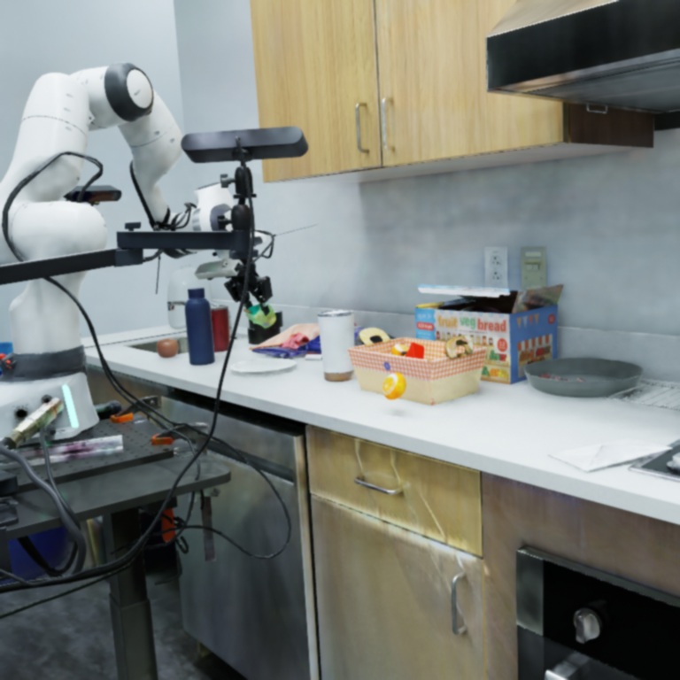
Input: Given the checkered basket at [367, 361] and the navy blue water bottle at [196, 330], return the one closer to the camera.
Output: The checkered basket
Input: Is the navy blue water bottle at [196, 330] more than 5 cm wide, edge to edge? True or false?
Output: True
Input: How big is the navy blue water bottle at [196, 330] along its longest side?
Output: 19 cm
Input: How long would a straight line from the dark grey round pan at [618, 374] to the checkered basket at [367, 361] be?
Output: 56 cm
